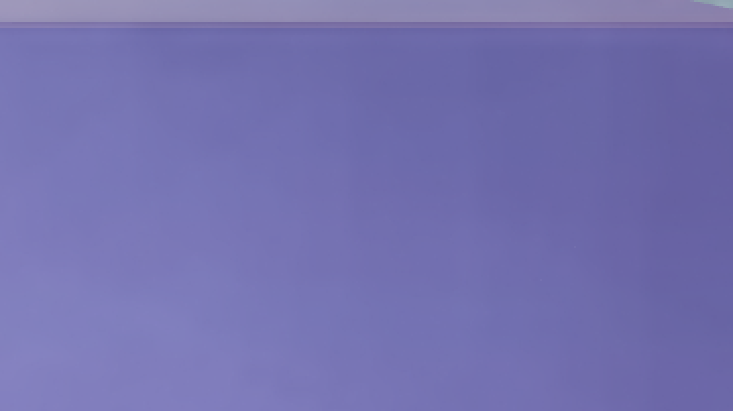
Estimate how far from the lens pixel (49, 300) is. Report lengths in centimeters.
Approximately 7.2 centimeters.
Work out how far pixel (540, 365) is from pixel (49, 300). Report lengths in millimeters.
Approximately 27 millimeters.
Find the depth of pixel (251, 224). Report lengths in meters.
Close to 0.072 meters.
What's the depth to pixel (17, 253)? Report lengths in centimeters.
Roughly 7.1 centimeters.
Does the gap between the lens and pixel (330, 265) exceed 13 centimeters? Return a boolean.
False
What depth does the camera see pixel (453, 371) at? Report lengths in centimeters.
Close to 7.5 centimeters.
